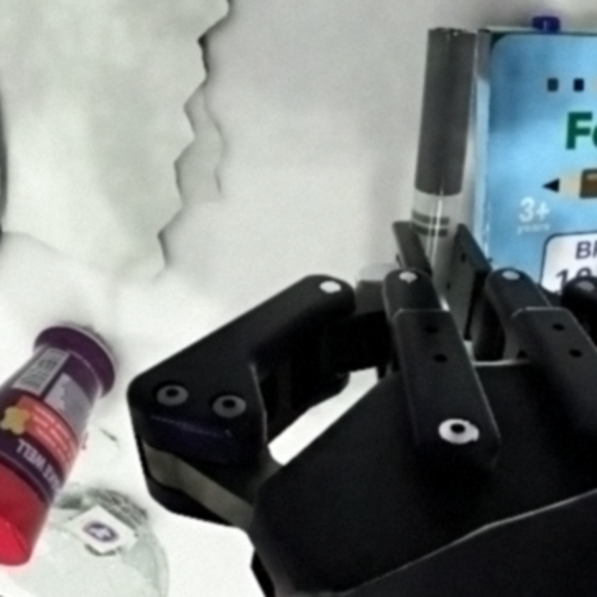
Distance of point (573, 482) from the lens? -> 7.0 centimeters.
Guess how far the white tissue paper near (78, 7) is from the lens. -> 18.5 centimeters.
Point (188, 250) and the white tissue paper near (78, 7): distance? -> 11.8 centimeters.
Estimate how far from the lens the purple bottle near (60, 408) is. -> 21.9 centimeters.
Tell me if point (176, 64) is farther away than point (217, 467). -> Yep.
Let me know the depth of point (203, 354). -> 9.7 centimeters.
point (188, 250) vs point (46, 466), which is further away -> Point (188, 250).
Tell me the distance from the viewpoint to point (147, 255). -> 23.9 centimeters.
